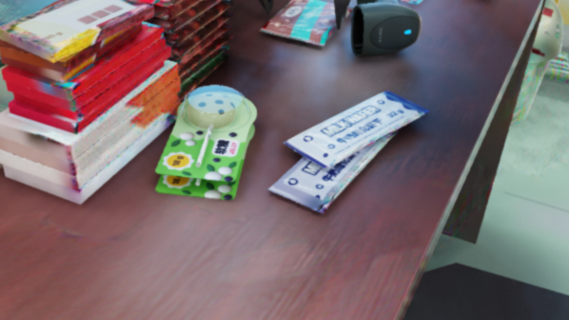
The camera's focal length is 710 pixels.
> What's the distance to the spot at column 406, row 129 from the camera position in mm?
773 mm
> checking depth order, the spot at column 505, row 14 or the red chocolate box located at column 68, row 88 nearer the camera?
the red chocolate box located at column 68, row 88
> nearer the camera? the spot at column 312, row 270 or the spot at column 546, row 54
the spot at column 312, row 270
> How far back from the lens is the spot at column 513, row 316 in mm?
1242 mm
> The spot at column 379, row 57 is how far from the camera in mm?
906 mm
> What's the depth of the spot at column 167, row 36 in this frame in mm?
735 mm
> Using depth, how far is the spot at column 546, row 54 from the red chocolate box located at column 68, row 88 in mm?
1738 mm
